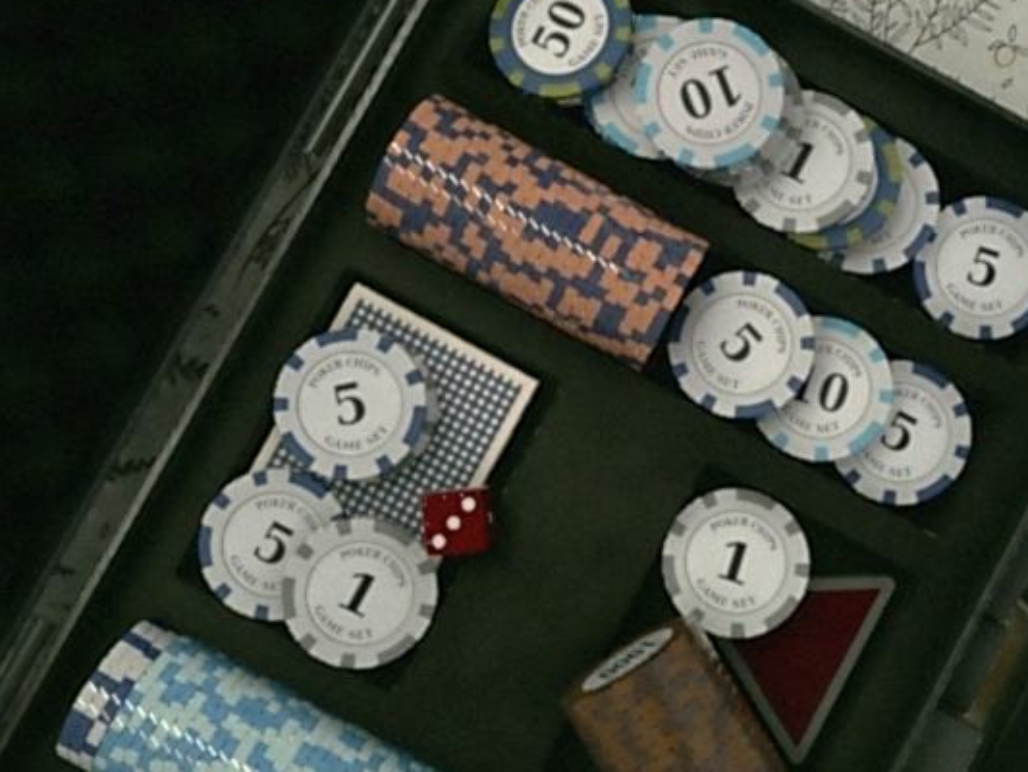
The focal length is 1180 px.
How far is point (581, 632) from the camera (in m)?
0.314
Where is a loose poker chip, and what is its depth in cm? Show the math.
Pixel: (681, 85)
Edges: (709, 19), (709, 169)
Apparent size = 169 - 19 = 150 px
Physical size ~ 4.0 cm
Depth = focal length * physical size / apparent size = 1180 * 4.0 / 150 = 31.5 cm
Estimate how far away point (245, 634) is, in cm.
31.1
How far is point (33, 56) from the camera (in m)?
0.274
